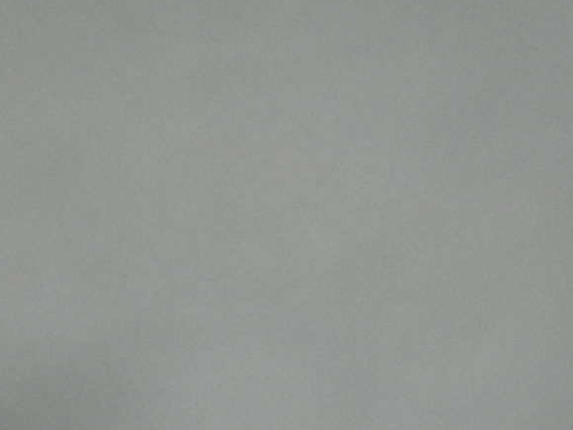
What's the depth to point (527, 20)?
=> 323 mm
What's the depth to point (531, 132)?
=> 333 mm
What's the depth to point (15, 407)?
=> 276 mm
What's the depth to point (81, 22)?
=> 261 mm
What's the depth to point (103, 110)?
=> 269 mm
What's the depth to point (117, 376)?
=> 287 mm
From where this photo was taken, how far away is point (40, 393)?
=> 278 mm
